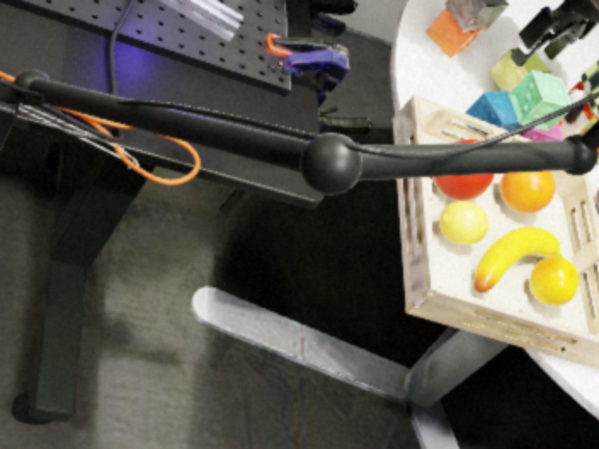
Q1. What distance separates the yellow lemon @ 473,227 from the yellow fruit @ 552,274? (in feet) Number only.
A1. 0.4

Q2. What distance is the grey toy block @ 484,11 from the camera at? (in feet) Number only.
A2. 4.6

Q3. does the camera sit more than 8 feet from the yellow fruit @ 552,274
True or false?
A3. false

